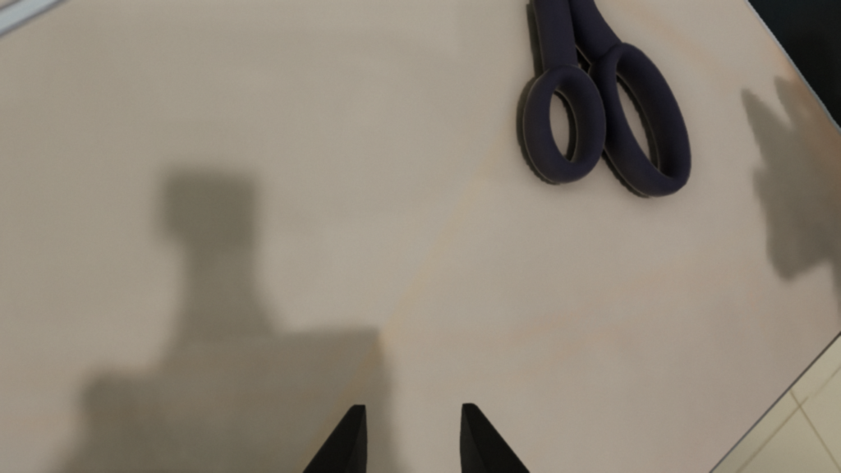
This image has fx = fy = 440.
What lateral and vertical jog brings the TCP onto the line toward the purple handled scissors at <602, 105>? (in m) Right: 0.084 metres / up: 0.061 metres
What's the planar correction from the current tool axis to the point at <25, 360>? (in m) Left: 0.131 metres / down: 0.015 metres
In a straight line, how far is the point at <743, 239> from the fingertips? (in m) 0.208 metres
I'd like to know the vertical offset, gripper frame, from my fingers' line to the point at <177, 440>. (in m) Down: 0.046 metres
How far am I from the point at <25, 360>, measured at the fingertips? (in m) 0.140 metres
